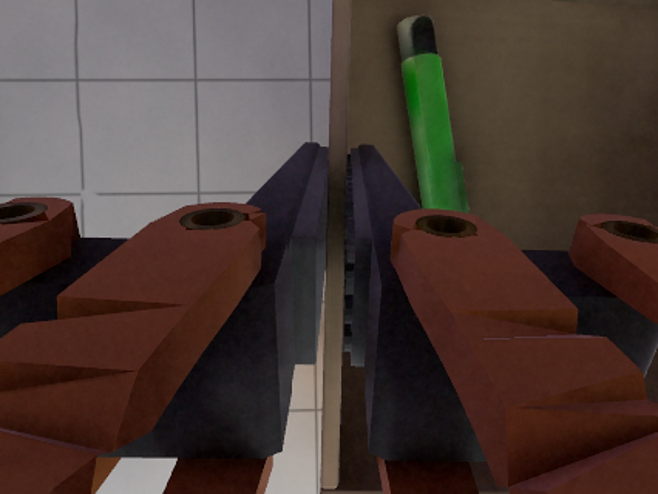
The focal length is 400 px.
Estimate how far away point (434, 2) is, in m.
0.218
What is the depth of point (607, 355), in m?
0.022
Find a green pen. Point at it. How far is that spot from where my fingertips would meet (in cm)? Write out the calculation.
Where the fingertips would meet: at (337, 185), depth: about 10.8 cm
Green pen: at (419, 71), depth: about 20.1 cm
Ahead = object depth - fingertip depth = 20.1 - 10.8 = 9.3 cm
Right of the fingertips: about 3.7 cm
Down from the fingertips: about -7.1 cm
Straight-line distance = sqrt(ahead^2 + right^2 + down^2) = sqrt(9.3^2 + 3.7^2 + (-7.1)^2) = 12.3 cm
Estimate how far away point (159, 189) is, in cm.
120.9
